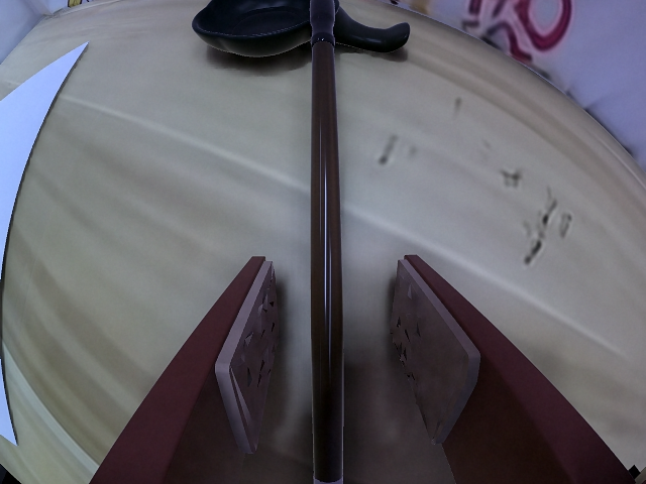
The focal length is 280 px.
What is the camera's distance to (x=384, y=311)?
0.080 meters

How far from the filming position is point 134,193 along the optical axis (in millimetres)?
90

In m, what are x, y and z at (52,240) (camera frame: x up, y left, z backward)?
(0.001, 0.122, -0.084)

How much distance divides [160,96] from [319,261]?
11.4cm

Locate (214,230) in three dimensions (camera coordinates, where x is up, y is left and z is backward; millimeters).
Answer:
(4, 35, -86)

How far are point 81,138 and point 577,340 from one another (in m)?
0.251

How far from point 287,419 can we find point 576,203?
5.98 inches

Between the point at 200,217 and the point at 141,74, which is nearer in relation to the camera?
the point at 200,217

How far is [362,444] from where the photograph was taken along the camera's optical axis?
0.224 ft

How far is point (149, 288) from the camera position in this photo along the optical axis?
0.080 metres

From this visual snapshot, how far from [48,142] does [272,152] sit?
0.482 feet

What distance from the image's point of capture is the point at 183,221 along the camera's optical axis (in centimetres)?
8.7

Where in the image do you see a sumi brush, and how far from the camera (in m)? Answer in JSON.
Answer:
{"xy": [323, 182], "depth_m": 0.067}

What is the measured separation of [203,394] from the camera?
2.6 cm

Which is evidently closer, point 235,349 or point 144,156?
point 235,349

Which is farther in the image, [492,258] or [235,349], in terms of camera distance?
[492,258]

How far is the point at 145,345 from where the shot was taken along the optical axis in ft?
0.245

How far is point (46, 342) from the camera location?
0.234ft
